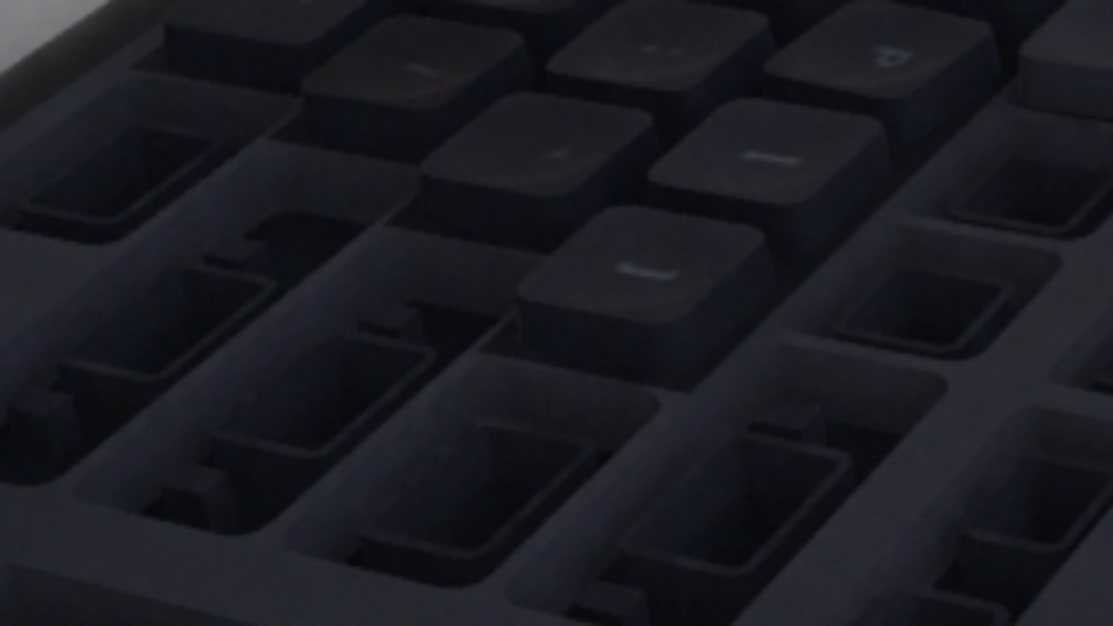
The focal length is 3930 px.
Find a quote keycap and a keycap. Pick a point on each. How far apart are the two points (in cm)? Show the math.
Quote keycap: at (481, 180), depth ≈ 31.8 cm
Keycap: at (810, 162), depth ≈ 31.6 cm
Offset in the image plane ≈ 2.7 cm
Depth offset = 31.8 - 31.6 = 0.2 cm
Total distance = sqrt(offset in the image plane^2 + depth offset^2) = sqrt(2.7^2 + 0.2^2) = 2.7 cm
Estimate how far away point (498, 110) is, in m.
0.329
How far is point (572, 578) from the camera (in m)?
0.279
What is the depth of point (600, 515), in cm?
28.2
